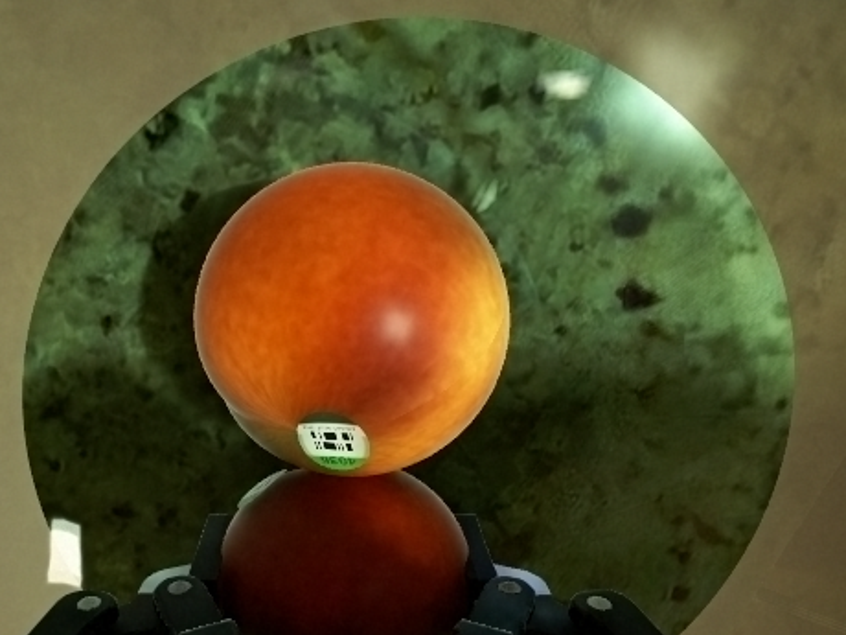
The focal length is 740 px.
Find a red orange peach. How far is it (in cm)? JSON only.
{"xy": [394, 308], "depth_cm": 14.3}
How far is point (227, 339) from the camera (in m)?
0.15
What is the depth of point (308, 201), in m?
0.15
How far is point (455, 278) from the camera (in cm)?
14.8
